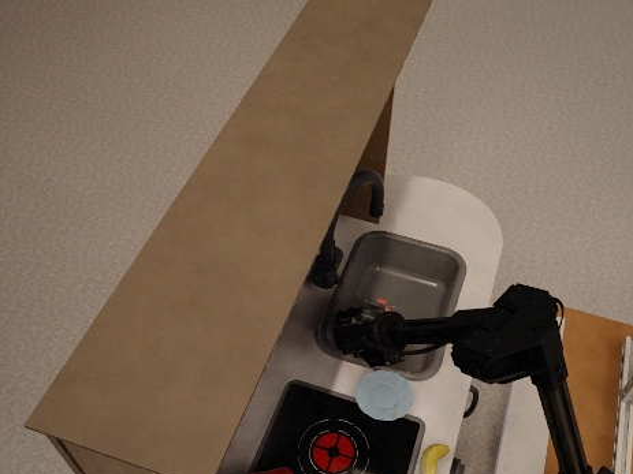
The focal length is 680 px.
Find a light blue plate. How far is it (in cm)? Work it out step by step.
Position in the image: (384, 394)
Edges: (355, 395), (414, 395)
Size in pixels = 414 − 355 = 59 px
Physical size ≈ 7.9 cm
Distance from the camera = focal length × physical size / size in pixels = 680 × 7.9 / 59 = 91.1 cm
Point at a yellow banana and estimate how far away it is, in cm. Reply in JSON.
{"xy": [432, 452], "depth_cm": 85.0}
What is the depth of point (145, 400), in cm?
44.2
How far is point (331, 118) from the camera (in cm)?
61.9
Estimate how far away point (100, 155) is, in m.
1.970
